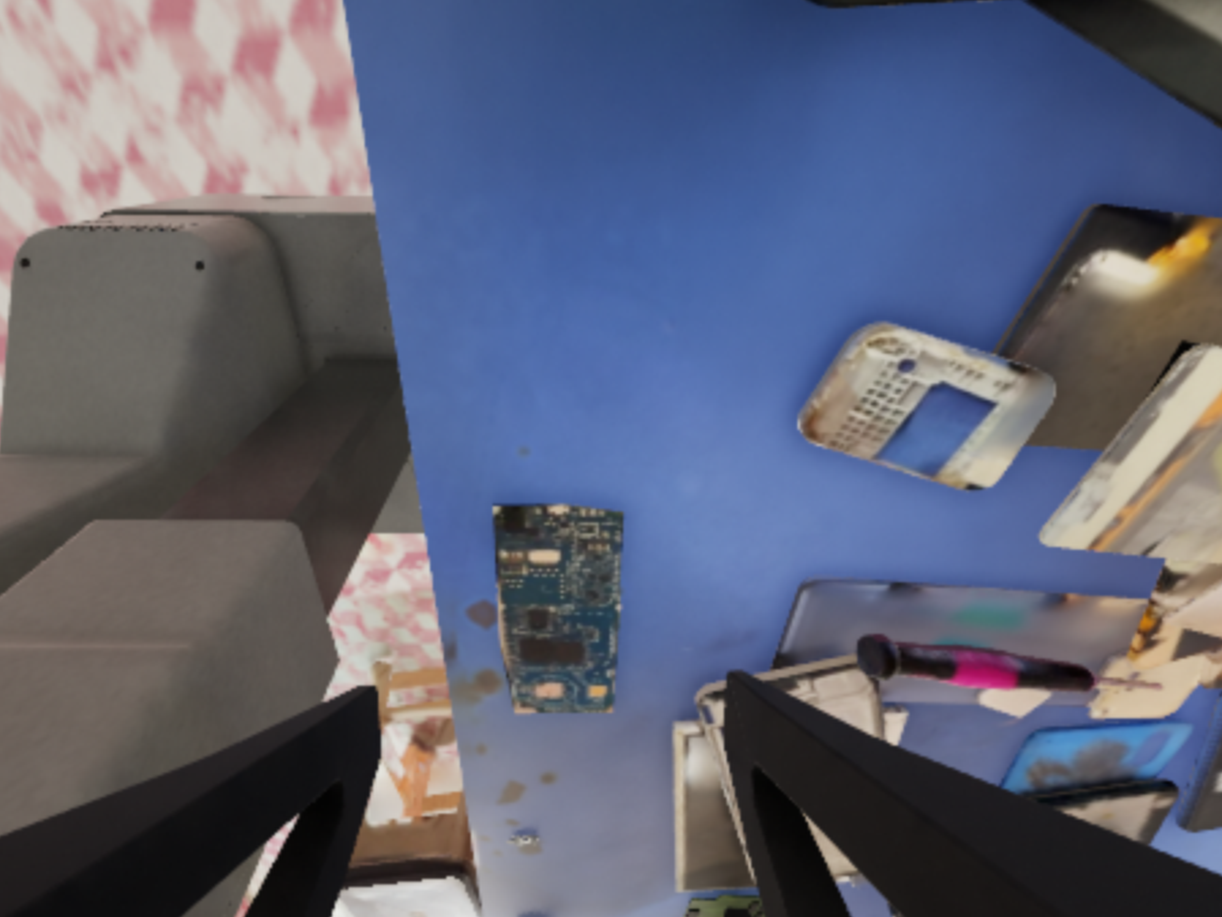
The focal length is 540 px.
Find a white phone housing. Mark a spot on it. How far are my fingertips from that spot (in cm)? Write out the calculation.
Where the fingertips would meet: at (550, 715), depth ≈ 9.2 cm
White phone housing: at (994, 398), depth ≈ 16.5 cm
Ahead = object depth - fingertip depth = 16.5 - 9.2 = 7.3 cm
Right of the fingertips ≈ 13.3 cm
Down from the fingertips ≈ -5.9 cm
Straight-line distance = √(ahead² + right² + down²) = √(7.3² + 13.3² + (-5.9)²) = 16.3 cm
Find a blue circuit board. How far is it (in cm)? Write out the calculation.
Location: (578, 673)
Edges: (498, 608), (619, 608)
Size in pixels = 619 - 498 = 121 px
Actual size ≈ 4.9 cm
Distance from the camera = focal length × actual size / size in pixels = 540 × 4.9 / 121 = 21.9 cm
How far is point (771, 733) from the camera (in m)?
0.07
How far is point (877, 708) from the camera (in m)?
0.24
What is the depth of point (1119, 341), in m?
0.16
